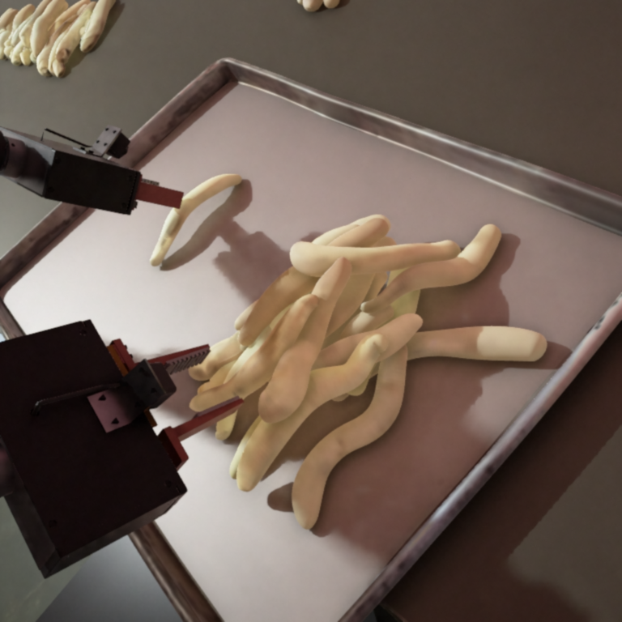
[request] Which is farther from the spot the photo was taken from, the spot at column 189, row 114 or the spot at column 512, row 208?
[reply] spot at column 189, row 114
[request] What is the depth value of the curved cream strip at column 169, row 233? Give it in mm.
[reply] 741
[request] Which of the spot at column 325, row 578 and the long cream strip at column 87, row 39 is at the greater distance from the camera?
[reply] long cream strip at column 87, row 39
